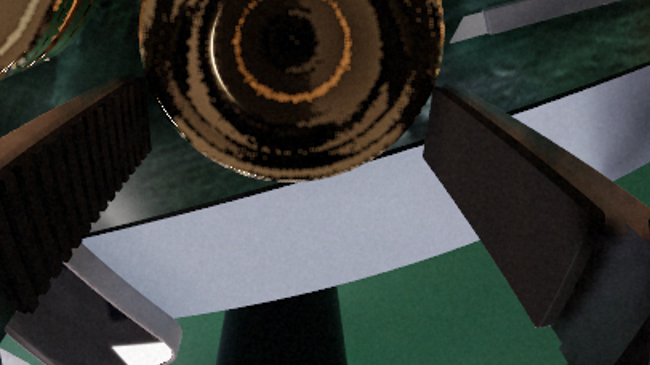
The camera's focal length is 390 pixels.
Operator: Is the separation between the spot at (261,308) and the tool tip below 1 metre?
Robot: yes
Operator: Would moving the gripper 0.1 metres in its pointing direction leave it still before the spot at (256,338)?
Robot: yes
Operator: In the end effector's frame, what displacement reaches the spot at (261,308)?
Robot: left 0.037 metres / down 0.346 metres / forward 0.250 metres
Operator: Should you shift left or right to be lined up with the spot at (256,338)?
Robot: left
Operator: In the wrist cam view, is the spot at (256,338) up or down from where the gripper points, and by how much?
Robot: down 0.347 metres
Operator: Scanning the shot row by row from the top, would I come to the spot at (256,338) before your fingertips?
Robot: no
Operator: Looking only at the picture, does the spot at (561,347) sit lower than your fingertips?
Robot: yes
